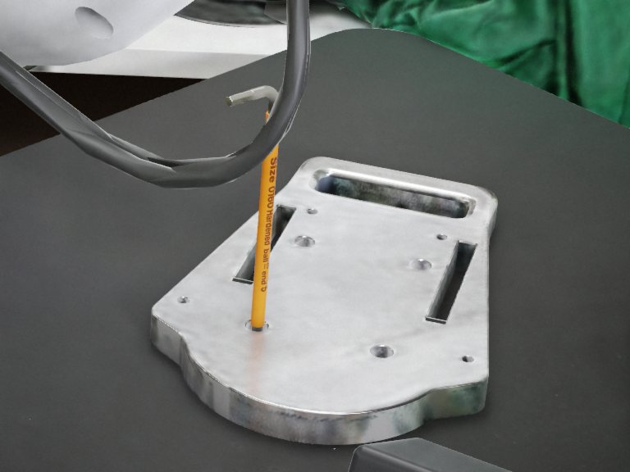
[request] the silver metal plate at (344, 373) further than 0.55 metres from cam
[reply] yep
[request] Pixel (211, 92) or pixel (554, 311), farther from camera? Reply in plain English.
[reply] Pixel (211, 92) is the more distant one.
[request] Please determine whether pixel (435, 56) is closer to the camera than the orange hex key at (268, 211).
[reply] nope
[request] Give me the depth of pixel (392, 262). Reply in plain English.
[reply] Close to 1.28 metres.
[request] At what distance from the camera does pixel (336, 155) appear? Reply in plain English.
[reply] The camera is 1.43 metres from pixel (336, 155).
